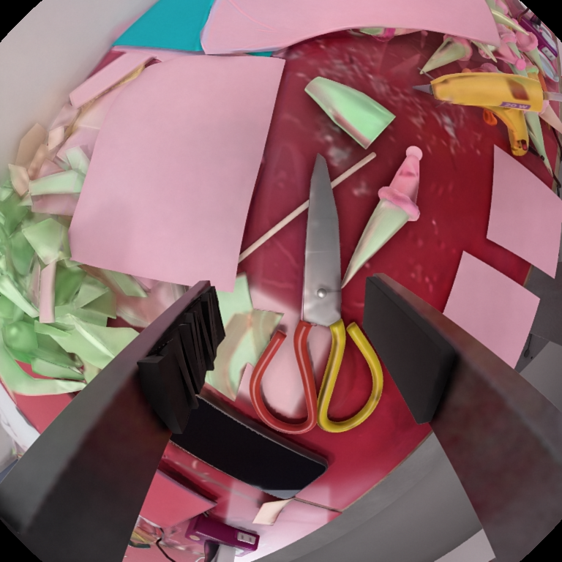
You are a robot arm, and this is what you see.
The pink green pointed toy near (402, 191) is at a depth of 15.8cm.
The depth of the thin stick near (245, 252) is 19.0cm.
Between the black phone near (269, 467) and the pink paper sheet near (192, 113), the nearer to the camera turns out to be the pink paper sheet.
